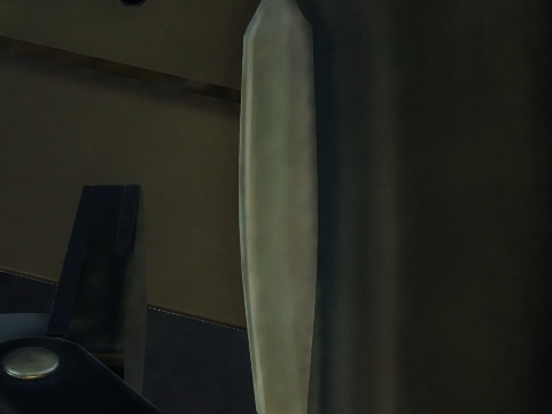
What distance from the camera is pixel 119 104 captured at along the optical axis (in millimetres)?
229

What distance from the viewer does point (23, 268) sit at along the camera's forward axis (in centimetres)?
23.1

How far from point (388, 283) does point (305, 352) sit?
0.017 meters

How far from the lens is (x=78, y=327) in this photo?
0.127 meters

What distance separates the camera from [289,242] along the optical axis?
0.639ft

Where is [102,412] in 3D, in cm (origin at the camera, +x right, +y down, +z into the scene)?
(-1.4, 1.7, 10.9)

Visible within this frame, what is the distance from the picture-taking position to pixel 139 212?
0.493 feet

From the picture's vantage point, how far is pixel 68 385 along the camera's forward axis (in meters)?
0.112

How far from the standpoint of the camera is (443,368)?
190mm

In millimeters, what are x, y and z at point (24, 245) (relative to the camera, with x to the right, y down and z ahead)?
(-43, 7, 231)

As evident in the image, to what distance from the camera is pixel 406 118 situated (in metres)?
0.185

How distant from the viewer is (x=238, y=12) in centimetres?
21.7

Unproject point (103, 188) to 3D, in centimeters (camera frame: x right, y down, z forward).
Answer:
(-2.0, -0.2, 15.4)
